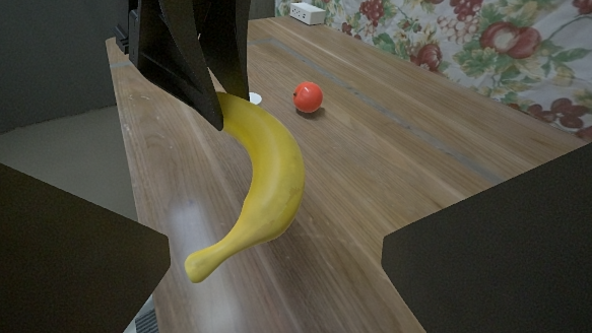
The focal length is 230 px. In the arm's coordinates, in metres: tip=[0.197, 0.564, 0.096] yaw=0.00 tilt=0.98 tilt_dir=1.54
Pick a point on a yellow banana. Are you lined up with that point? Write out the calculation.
Yellow banana: pixel (265, 203)
Spot straight below the gripper: (269, 329)
Gap right in the picture ~ -0.005 m
Gap up in the picture ~ 0.038 m
Picture right, in the arm's axes = (cos(yaw), sin(yaw)) = (cos(0.00), sin(0.00)) = (1.000, 0.000)
Picture up, in the arm's axes = (-sin(yaw), cos(yaw)) = (0.000, 1.000)
Move = gap right * picture right + gap up * picture up = -0.005 * (1.000, 0.000) + 0.038 * (0.000, 1.000) = (-0.005, 0.038) m
Goal = tip + move = (0.197, 0.564) + (-0.005, 0.038) = (0.192, 0.602) m
Length of the move = sqrt((-0.005)**2 + 0.038**2) = 0.038 m
Lined up (within 0.02 m)? 0.038 >= 0.02, so no
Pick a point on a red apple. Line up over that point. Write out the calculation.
Red apple: pixel (308, 103)
Spot straight below the gripper: (269, 329)
Gap right in the picture ~ 0.063 m
Gap up in the picture ~ 0.327 m
Picture right, in the arm's axes = (cos(yaw), sin(yaw)) = (cos(0.00), sin(0.00)) = (1.000, 0.000)
Picture up, in the arm's axes = (-sin(yaw), cos(yaw)) = (0.000, 1.000)
Move = gap right * picture right + gap up * picture up = 0.063 * (1.000, 0.000) + 0.327 * (0.000, 1.000) = (0.063, 0.327) m
Goal = tip + move = (0.197, 0.564) + (0.063, 0.327) = (0.260, 0.891) m
Length of the move = sqrt(0.063**2 + 0.327**2) = 0.333 m
Lined up before the move (within 0.02 m)? 0.333 >= 0.02, so no
